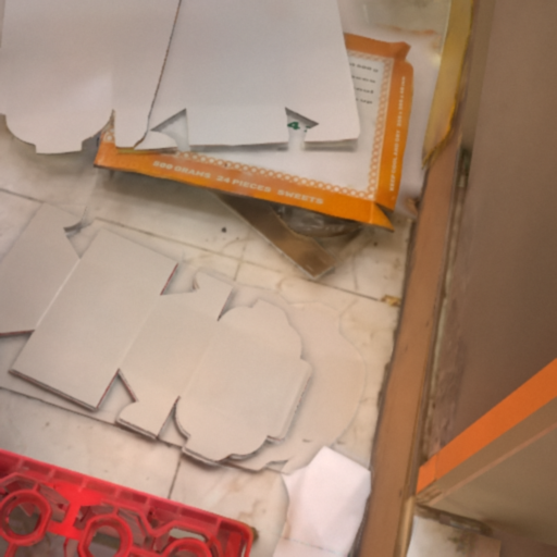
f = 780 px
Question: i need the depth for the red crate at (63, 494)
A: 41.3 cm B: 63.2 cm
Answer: B

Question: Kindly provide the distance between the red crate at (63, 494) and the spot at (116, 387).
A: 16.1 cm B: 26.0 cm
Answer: B

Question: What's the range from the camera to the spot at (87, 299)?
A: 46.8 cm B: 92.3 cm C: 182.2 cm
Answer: B

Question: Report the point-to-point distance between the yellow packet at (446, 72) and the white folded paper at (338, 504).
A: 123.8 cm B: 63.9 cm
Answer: B

